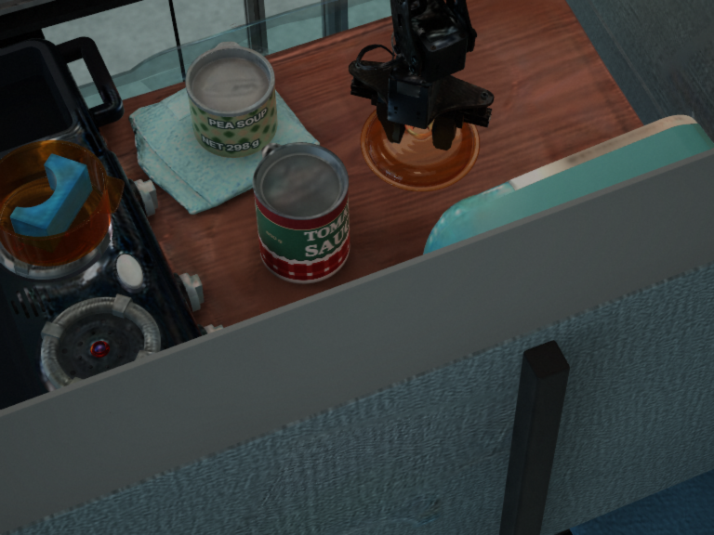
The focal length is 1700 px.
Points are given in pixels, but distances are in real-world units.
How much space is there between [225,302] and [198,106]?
0.492ft

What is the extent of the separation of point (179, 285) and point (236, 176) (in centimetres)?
12.4

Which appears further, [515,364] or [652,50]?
[652,50]

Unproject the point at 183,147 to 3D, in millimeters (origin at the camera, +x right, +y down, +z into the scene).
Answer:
(-134, -93, 1318)

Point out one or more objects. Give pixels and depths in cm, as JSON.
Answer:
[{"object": "light turquoise folded cloth", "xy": [154, 133], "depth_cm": 132.6}, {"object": "tomato sauce can", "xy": [323, 236], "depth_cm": 121.0}, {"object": "white stove button", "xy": [125, 263], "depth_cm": 121.4}, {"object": "blue arch block", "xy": [67, 188], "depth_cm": 120.3}, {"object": "stove knob", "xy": [197, 294], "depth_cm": 122.1}]

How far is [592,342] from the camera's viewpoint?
104.1cm

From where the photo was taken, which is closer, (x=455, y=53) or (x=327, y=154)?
(x=455, y=53)

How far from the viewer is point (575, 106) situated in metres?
1.347

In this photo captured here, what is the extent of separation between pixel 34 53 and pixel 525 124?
39.0 cm

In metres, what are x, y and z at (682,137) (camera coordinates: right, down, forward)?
(0.217, -0.086, 1.133)

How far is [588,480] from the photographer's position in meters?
1.214

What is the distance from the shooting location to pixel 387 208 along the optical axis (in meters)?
1.294

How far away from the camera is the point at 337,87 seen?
1361mm

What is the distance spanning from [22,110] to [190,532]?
455 mm

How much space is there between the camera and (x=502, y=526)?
1.203 meters

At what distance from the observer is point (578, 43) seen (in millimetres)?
1384

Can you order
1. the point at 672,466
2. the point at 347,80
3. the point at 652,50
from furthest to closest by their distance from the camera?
1. the point at 652,50
2. the point at 347,80
3. the point at 672,466

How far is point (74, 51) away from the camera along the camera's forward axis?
1.344 metres
